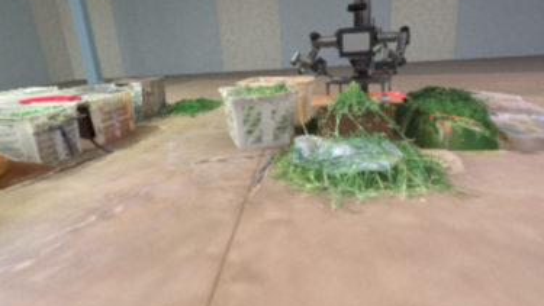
Input: Which sits further from the lens, the white plastic crate at <286, 99> or the clear plastic bag at <338, 151>? Tell me briefly.
Output: the white plastic crate
Input: will need to grip the white plastic crate at <286, 99>, how wide is it
Tell me briefly.
Output: 0.34 m wide.
